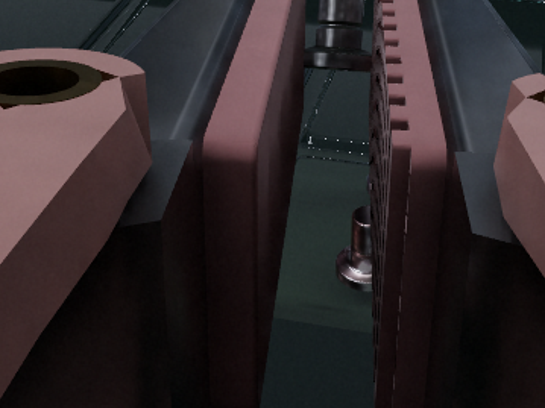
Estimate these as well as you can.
**Question:** Do you think the surface at (229,102) or the flanged metal fitting @ (340,46) is closer to the camera? Format: JSON
**Answer:** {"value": "surface at (229,102)"}

**Question:** Could you work out the distance between the surface at (421,79) and the flanged metal fitting @ (340,46) (mm)? Format: JSON
**Answer:** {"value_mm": 45}

**Question:** Tell me the distance from the viewpoint to the surface at (421,79). Use mm. Format: JSON
**Answer:** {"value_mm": 63}

**Question:** what depth is the surface at (377,407) at
Use mm. Format: JSON
**Answer:** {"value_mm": 61}

**Question:** Please identify which of the surface at (437,44) and the surface at (457,326) is nearest the camera. Format: JSON
**Answer:** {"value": "surface at (457,326)"}

**Question:** Estimate the distance from the camera to the surface at (223,219). Use mm. Format: JSON
**Answer:** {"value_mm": 55}

**Question:** What's the depth to the surface at (179,155) (mm)? Format: JSON
**Answer:** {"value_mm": 48}

**Question:** Please estimate how far the surface at (437,44) lies from the surface at (223,219). Use mm. Format: JSON
**Answer:** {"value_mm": 23}

